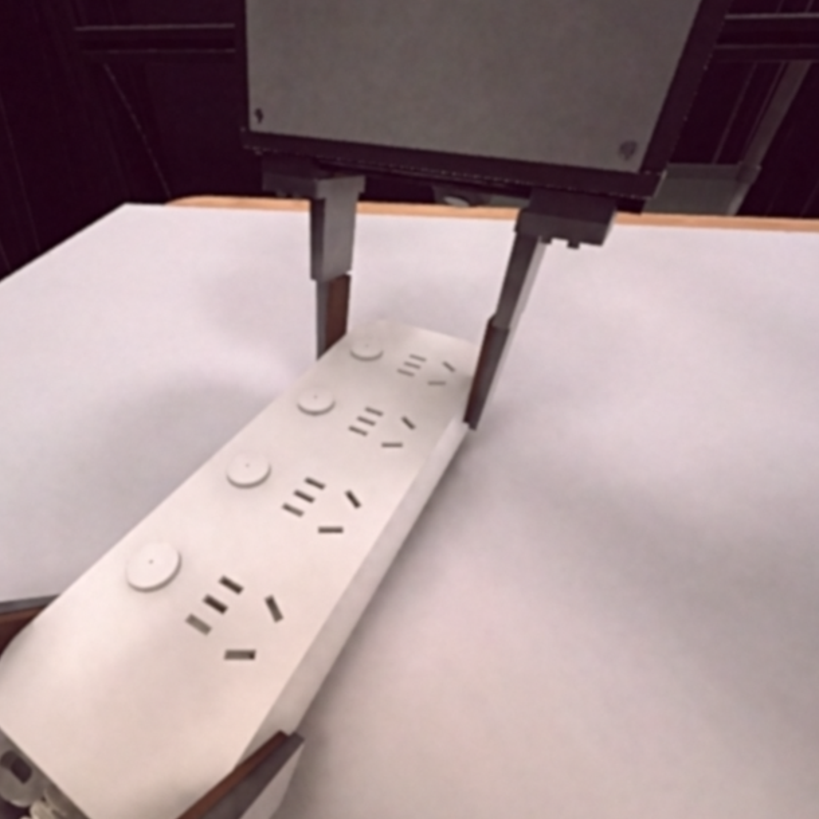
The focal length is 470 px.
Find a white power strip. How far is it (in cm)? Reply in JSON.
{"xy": [204, 624], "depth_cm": 12.3}
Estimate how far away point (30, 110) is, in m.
1.182
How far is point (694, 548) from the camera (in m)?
0.173
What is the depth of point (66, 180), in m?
1.310
